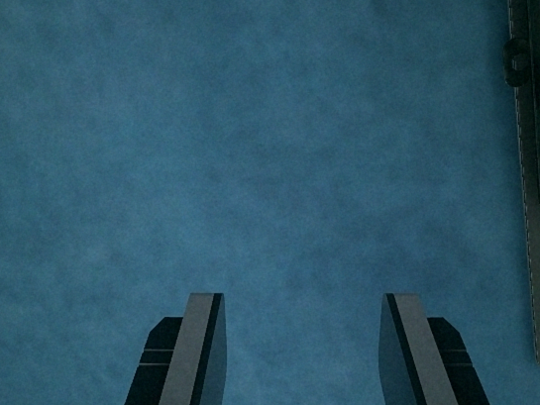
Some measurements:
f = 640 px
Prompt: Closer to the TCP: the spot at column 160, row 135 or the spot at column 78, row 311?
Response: the spot at column 160, row 135

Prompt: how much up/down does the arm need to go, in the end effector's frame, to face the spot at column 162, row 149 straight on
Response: up by 16 mm

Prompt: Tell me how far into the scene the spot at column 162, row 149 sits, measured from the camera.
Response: 195 mm

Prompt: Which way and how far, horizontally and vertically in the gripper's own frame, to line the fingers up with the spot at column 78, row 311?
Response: left by 76 mm; down by 45 mm

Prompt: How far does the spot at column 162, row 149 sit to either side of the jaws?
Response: left by 42 mm

